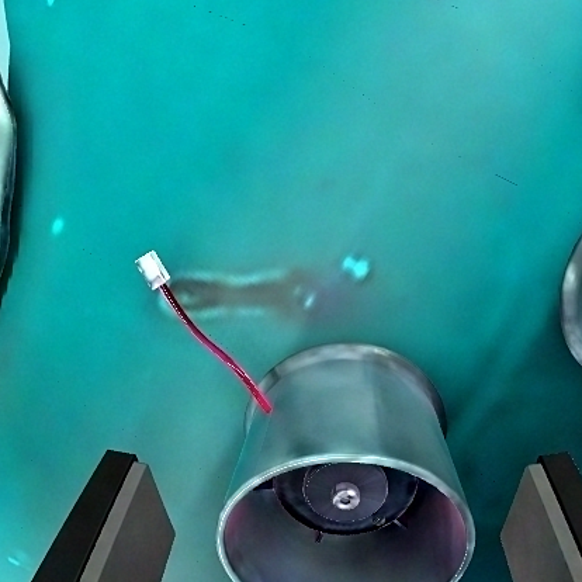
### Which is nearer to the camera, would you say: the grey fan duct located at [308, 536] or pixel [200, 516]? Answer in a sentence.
Of the grey fan duct located at [308, 536] and pixel [200, 516], the shallower in depth is the grey fan duct located at [308, 536].

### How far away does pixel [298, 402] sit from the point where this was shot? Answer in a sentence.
In this image, the depth of pixel [298, 402] is roughly 0.106 meters.

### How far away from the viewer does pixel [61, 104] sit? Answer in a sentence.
The estimated depth of pixel [61, 104] from the camera is 0.126 meters.

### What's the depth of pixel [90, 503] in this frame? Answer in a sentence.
Relative to the camera, pixel [90, 503] sits at a depth of 0.078 meters.

